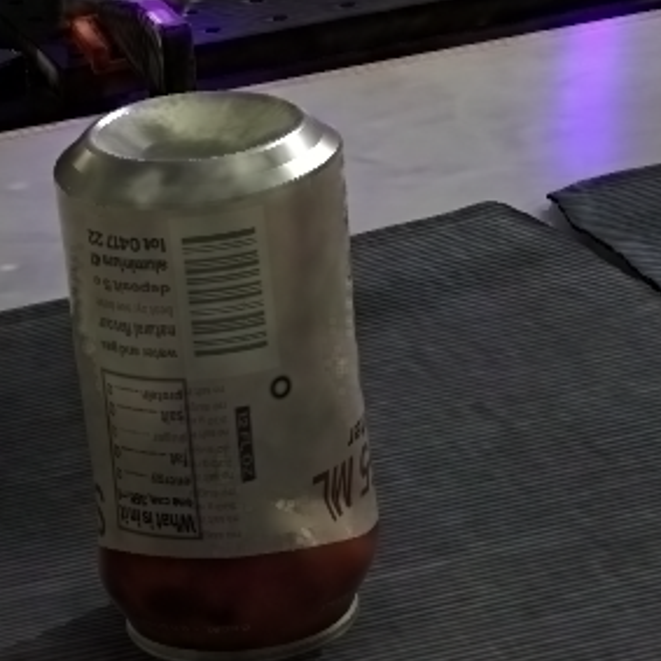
Straight-line distance, point (225, 318) to point (384, 38)?
Options: 13.5 centimeters | 55.5 centimeters | 27.3 centimeters | 6.6 centimeters
-> 55.5 centimeters
Kindly provide the distance between point (634, 29) and point (449, 38).
Options: 4.8 centimeters | 9.7 centimeters
-> 9.7 centimeters
quick q: point (634, 29) farther from cam than point (479, 648)?
Options: Yes | No
-> Yes
Depth estimate for point (171, 150), please.
Options: 63.7 centimeters | 93.5 centimeters
-> 93.5 centimeters
